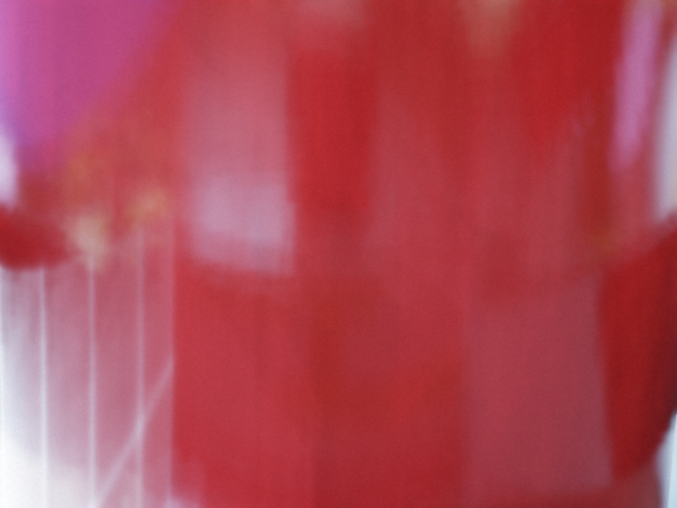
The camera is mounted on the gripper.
<question>Checking: how far is the point at [293, 235] from my camera right now, in cm?</question>
<answer>3.9</answer>
<question>For this image, determine the depth of the point at [219, 128]. (in cm)</question>
<answer>3.9</answer>
<question>From the camera, how far is the point at [177, 463], in cm?</question>
<answer>4.3</answer>
<question>How far away does the point at [194, 160] sit from the point where this was shot, in cm?</question>
<answer>3.9</answer>
<question>Estimate depth: the point at [22, 443]. (in cm)</question>
<answer>5.1</answer>
